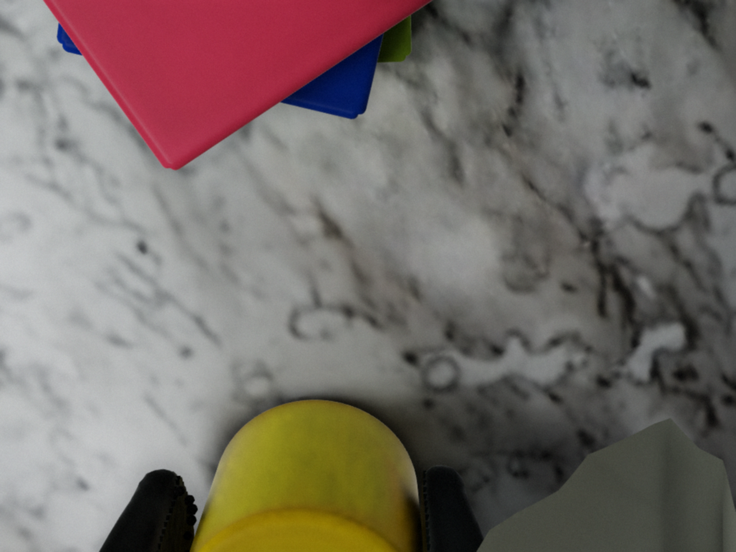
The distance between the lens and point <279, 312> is 0.12 meters.
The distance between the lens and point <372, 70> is 0.08 meters.
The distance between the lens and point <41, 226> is 0.12 meters.
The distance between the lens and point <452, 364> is 0.13 meters.
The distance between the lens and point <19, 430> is 0.13 meters.
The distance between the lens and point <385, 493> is 0.11 meters.
